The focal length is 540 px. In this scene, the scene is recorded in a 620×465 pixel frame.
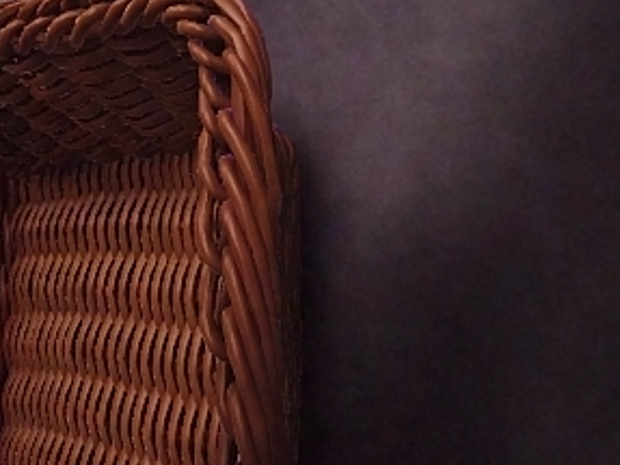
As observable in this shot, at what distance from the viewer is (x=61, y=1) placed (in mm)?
122

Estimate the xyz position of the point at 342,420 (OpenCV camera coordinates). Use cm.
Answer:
(0.9, 5.1, 15.7)

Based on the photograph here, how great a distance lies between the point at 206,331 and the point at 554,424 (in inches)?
3.30

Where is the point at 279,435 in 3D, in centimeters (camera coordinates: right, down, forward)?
(-0.6, 3.6, 10.1)

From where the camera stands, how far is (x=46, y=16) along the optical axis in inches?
4.90

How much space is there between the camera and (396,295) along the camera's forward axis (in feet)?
0.488

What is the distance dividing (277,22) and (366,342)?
0.333ft

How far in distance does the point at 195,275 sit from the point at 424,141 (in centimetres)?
7.9

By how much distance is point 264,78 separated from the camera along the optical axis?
3.90 inches

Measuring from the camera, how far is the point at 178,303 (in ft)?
0.551

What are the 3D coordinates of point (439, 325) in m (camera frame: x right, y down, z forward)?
(0.033, 0.023, 0.143)

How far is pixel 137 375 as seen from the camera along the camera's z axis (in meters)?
0.177

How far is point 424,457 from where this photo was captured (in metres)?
0.145

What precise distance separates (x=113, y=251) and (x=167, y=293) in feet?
0.099

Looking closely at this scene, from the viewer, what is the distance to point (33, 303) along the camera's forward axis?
0.690 feet

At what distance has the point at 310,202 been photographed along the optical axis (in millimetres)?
162
